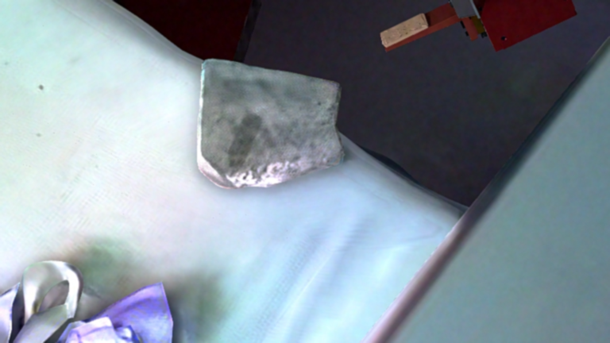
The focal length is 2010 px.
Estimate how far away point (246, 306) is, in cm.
164.6
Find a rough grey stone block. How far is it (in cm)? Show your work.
Location: (282, 125)
Edges: (197, 123), (337, 126)
Span in the image = √((337 - 197)² + (126 - 123)²) = 140 px
Actual span ≈ 11.8 cm
Depth = focal length × actual span / span in the image = 2010 × 11.8 / 140 = 169.4 cm
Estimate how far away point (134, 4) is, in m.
2.407
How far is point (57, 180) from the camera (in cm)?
169.6
